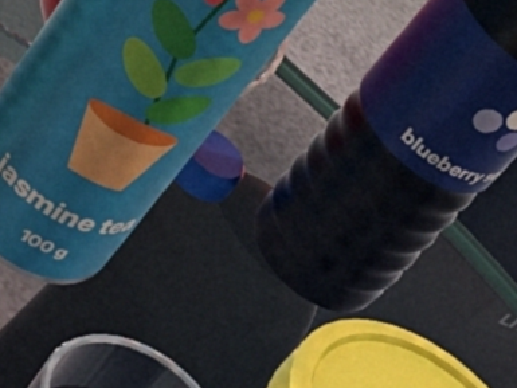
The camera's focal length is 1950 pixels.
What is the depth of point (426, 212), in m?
0.727
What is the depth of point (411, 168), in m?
0.710
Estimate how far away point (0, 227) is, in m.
0.667
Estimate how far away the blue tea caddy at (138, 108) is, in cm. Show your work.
Actual size: about 6.4 cm
Opposite edges: (40, 30), (193, 152)
Apparent size = sqrt((193 - 40)^2 + (152 - 30)^2) = 196 px
Depth = focal length * actual size / apparent size = 1950 * 6.4 / 196 = 63.7 cm
